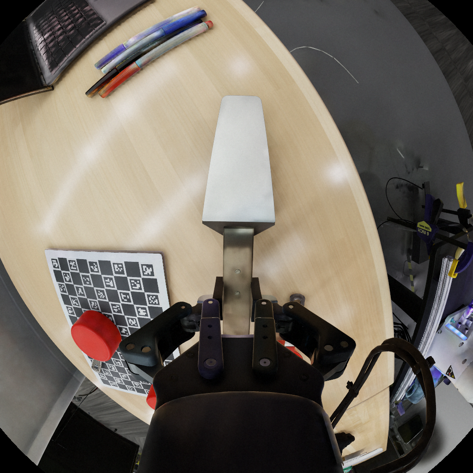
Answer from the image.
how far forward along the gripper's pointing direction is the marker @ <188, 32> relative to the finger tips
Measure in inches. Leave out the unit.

1.5

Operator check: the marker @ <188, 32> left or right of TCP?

left

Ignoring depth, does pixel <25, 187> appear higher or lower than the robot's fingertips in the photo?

higher

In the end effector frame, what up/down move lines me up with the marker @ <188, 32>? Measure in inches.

10.6 up

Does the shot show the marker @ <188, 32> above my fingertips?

yes

